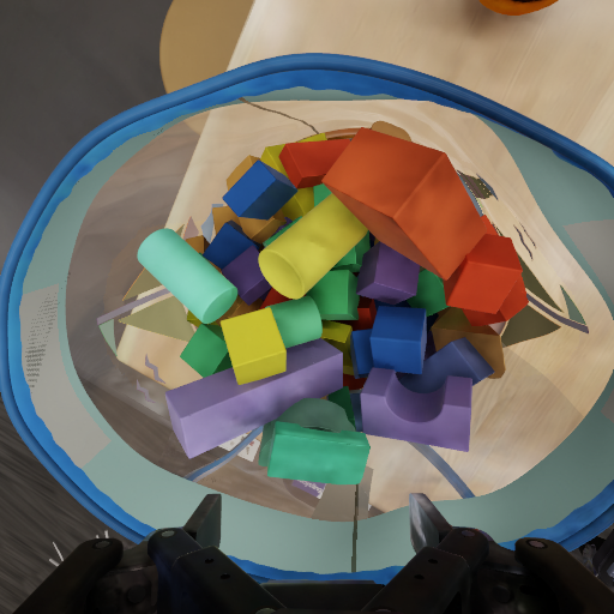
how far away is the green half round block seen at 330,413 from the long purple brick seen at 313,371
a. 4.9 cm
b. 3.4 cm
b
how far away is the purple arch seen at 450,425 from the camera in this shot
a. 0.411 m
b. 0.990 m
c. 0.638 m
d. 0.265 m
d
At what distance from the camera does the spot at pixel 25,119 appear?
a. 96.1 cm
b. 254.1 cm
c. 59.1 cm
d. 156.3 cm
d
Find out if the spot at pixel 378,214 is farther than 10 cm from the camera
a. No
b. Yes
b
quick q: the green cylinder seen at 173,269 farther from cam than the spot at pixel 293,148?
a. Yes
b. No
b
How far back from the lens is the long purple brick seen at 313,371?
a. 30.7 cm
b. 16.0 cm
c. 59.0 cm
a
